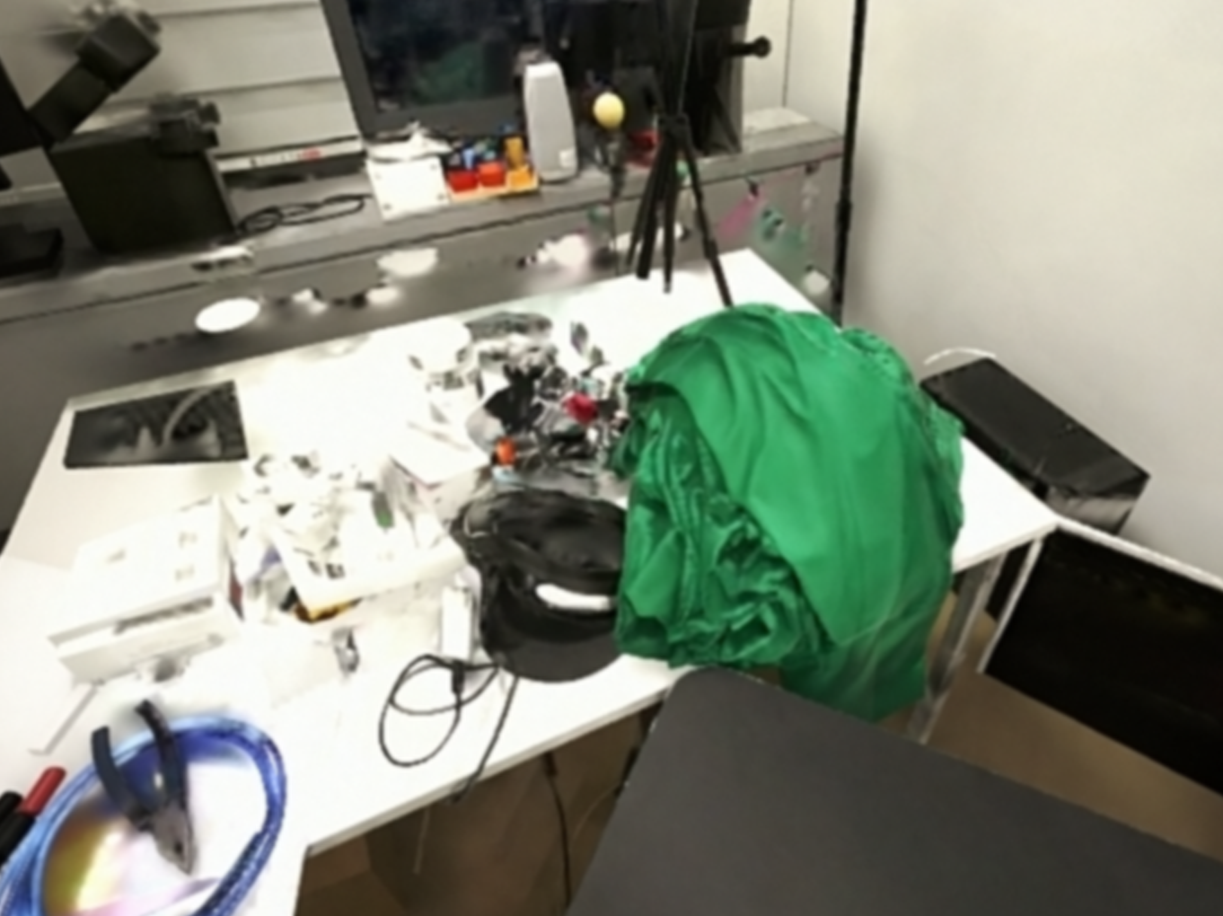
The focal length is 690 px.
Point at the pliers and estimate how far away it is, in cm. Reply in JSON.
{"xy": [165, 826], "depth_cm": 60.9}
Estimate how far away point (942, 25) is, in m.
1.549
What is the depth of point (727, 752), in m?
0.644
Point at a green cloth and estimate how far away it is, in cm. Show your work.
Position in the image: (788, 450)
Opposite edges: (741, 669), (830, 320)
Apparent size = sqrt((830 - 741)**2 + (669 - 320)**2) = 360 px
Physical size ~ 40.7 cm
Depth = focal length * physical size / apparent size = 690 * 40.7 / 360 = 78.0 cm
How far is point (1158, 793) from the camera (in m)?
1.240
